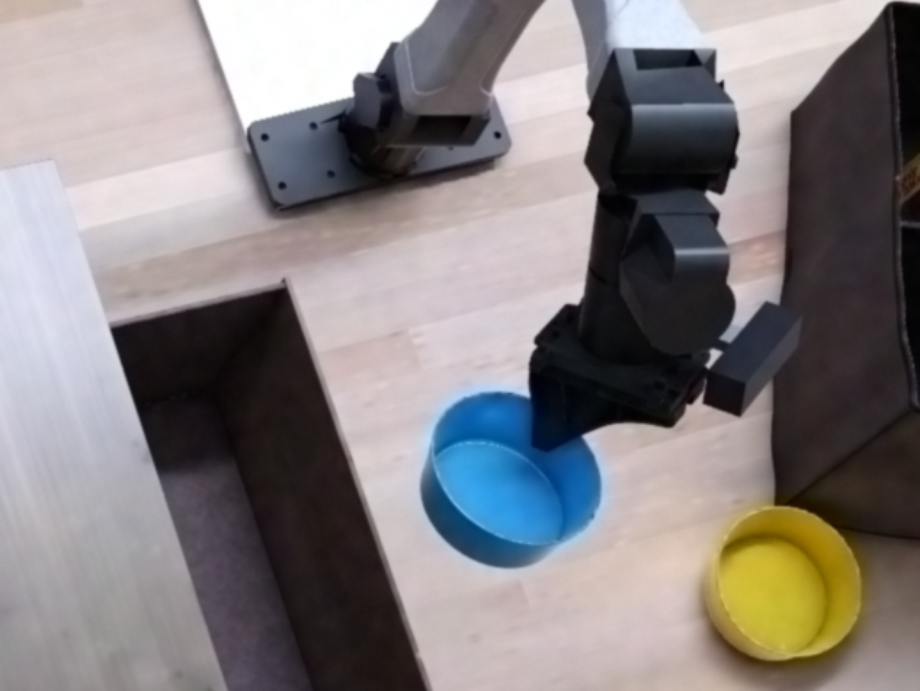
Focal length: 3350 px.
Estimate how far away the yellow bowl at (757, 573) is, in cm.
249.6
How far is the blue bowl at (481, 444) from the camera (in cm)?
213.2
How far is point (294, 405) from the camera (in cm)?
226.8
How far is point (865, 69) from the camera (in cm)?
250.0
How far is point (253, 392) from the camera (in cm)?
233.3
